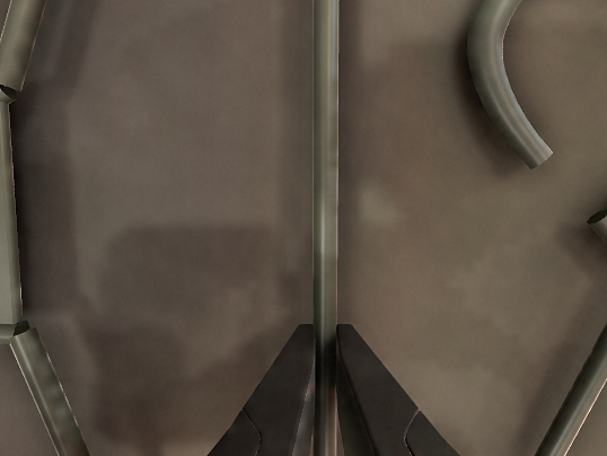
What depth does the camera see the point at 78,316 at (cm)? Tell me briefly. It's roughly 11.7 cm from the lens.
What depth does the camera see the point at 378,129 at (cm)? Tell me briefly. It's roughly 11.6 cm from the lens.
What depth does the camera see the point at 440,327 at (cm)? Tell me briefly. It's roughly 12.2 cm from the lens.
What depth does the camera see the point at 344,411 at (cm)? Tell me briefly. It's roughly 8.5 cm from the lens.
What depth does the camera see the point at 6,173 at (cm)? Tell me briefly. It's roughly 9.7 cm from the lens.
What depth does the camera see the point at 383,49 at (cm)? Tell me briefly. It's roughly 11.4 cm from the lens.
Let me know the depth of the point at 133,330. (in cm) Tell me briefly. About 11.8 cm.
